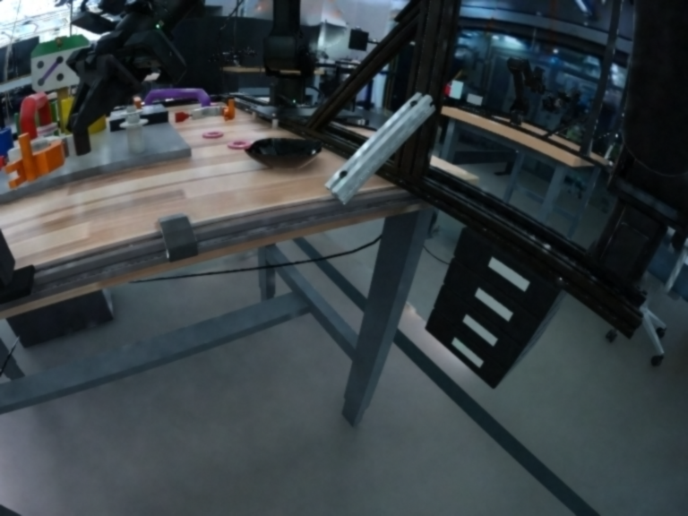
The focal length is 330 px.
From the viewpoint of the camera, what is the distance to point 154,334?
109.6 cm

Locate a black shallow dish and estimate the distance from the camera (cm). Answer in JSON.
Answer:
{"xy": [270, 152], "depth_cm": 41.2}

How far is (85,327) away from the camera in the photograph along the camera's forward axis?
1.020 m

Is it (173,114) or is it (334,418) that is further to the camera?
(334,418)

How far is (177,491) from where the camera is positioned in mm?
650

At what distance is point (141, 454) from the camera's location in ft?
2.322

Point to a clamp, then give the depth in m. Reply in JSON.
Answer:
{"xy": [38, 153], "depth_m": 0.186}

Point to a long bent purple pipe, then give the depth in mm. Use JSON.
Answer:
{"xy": [199, 91], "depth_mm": 635}

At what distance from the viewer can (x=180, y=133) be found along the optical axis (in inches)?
19.79

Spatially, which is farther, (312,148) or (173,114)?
(173,114)

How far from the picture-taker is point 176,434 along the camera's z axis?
0.794 m

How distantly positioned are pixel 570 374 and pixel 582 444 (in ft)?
1.199

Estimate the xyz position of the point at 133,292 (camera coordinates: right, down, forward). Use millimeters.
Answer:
(-954, 157, 1259)

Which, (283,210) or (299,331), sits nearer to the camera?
(283,210)

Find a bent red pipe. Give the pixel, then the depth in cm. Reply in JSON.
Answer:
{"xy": [45, 119], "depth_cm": 30.9}

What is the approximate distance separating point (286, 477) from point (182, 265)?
0.784 m

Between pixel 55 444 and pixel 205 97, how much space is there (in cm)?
113.6

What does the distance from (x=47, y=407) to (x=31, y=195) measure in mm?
980

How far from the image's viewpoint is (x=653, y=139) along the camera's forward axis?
0.061m

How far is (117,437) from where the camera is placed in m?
0.725

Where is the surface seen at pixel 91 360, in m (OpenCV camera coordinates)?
(-0.644, 0.262, 0.626)
